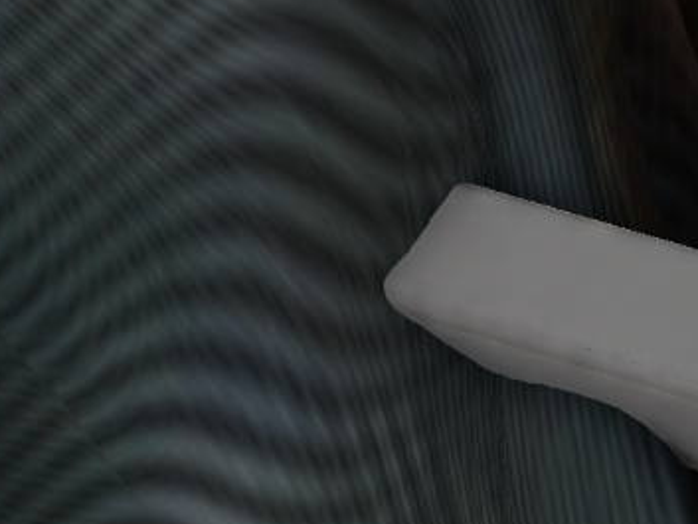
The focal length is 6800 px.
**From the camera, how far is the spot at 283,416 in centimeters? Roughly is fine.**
47

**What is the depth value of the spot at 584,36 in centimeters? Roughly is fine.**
48

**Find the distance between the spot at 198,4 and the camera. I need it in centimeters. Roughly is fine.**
47

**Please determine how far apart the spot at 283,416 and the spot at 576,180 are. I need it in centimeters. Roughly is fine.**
3

